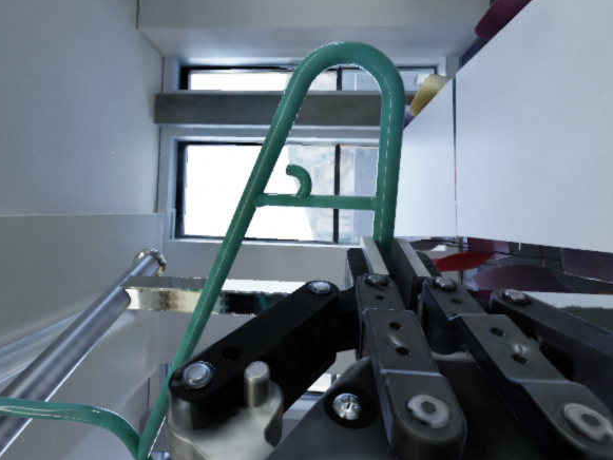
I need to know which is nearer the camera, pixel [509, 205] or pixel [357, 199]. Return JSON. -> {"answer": "pixel [357, 199]"}
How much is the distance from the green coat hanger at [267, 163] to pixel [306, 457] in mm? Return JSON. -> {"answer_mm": 103}
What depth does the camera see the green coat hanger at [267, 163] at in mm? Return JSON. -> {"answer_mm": 146}
